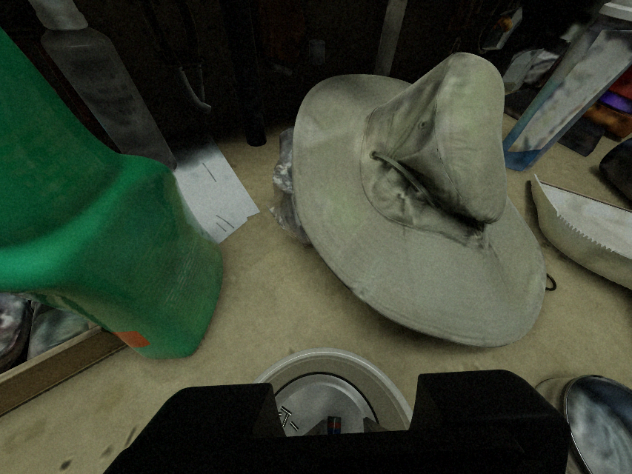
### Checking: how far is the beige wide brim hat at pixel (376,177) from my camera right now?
9 in

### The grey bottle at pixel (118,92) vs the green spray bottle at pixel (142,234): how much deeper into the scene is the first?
4 in

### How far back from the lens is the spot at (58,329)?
7 in

